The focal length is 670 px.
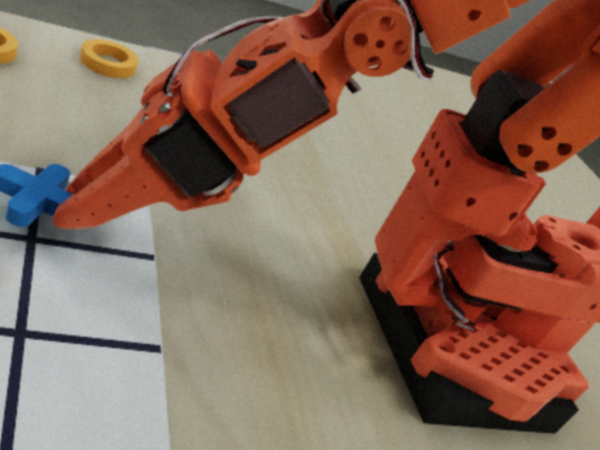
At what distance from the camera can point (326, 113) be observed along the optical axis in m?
0.253

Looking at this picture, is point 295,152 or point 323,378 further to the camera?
point 295,152

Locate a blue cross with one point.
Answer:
(38, 195)

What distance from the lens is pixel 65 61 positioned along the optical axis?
0.466m

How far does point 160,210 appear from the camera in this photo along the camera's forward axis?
37.2cm

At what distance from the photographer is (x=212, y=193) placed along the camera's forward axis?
0.276m

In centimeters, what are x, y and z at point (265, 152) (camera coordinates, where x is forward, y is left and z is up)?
(26.0, 1.4, 2.8)

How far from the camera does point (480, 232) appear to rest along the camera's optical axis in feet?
1.027

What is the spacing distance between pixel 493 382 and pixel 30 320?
0.209 meters

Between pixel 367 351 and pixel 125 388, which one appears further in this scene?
pixel 367 351

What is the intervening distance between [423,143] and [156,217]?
147mm

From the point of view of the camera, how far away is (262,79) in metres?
0.244

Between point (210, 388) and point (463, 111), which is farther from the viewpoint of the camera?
point (463, 111)

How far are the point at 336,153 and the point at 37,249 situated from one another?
0.265m

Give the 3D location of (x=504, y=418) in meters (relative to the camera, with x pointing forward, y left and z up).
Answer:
(0.335, -0.097, -0.093)

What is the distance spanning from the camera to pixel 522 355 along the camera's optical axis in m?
0.343

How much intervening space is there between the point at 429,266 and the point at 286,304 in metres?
0.074

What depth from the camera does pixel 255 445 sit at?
27.2cm
